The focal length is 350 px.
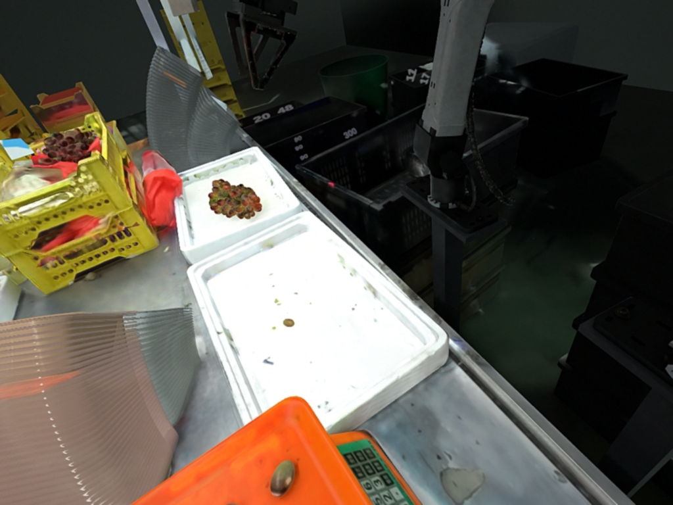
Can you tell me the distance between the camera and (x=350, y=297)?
643mm

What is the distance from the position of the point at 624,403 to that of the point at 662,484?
23.6cm

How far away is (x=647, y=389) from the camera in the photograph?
33.16 inches

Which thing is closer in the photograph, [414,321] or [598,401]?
[414,321]

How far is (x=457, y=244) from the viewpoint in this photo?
28.47 inches

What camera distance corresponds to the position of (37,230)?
78.7 cm

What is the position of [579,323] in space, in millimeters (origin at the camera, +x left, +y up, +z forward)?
(-640, -186, 933)

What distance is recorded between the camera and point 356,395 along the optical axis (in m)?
0.469

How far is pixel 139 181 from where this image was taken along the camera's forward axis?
1.127 metres

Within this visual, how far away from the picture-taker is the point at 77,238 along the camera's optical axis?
84.2cm

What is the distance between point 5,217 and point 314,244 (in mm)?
687

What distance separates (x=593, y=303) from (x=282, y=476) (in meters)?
0.876

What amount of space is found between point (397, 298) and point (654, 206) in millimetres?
648

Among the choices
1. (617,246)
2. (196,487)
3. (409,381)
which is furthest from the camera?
(617,246)

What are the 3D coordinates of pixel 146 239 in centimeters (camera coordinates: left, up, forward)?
(49.0, 3.3, 91.4)

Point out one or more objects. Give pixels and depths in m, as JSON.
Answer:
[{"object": "yellow plastic crate", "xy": [20, 234], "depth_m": 0.775}, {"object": "loose grape", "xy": [287, 472], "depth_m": 0.335}, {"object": "white tray", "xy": [370, 342], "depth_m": 0.562}]

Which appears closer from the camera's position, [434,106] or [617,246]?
[434,106]

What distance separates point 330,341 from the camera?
578 millimetres
